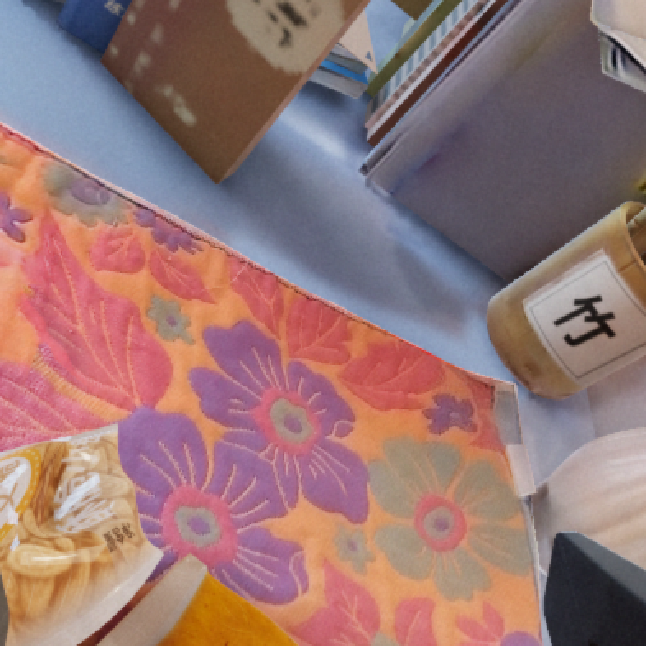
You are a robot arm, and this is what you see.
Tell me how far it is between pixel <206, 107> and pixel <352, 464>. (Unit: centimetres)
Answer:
23.7
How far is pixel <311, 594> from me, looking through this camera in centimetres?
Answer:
40.5
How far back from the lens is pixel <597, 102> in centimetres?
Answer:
61.0
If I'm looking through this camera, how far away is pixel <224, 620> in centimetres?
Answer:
33.9
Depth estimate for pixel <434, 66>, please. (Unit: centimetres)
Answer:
63.0
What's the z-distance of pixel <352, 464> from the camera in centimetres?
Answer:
47.2
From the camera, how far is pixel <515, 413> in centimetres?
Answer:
57.1
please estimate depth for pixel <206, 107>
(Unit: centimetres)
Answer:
51.8
